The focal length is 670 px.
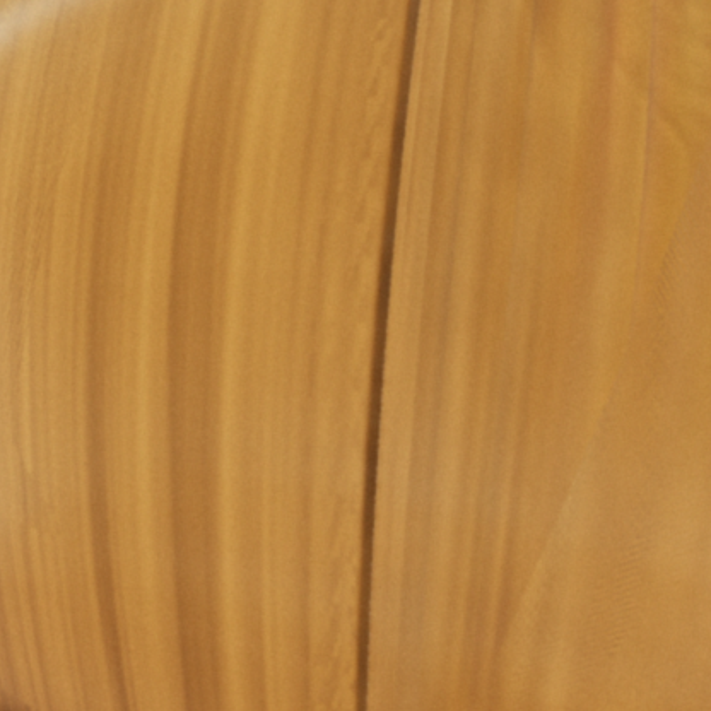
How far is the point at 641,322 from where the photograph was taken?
139mm

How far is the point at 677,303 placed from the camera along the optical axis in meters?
0.135

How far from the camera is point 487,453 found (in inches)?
6.16

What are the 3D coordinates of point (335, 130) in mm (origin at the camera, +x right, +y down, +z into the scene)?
(-7, -62, 177)

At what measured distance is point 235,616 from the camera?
0.645 feet

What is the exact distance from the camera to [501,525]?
155 millimetres

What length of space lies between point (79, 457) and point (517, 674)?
0.170m

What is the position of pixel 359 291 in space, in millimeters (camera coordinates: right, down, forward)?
(1, -17, 173)

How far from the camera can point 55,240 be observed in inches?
9.30

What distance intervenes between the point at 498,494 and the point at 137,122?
17.0 cm

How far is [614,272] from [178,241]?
0.423ft

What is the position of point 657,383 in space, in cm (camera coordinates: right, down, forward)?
(6.6, 0.4, 13.7)

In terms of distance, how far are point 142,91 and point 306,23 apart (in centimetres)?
6.5

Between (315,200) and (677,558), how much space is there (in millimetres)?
129

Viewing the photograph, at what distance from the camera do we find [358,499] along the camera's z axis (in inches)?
6.85

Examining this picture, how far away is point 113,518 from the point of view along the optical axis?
0.731ft

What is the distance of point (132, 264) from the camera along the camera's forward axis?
0.215m
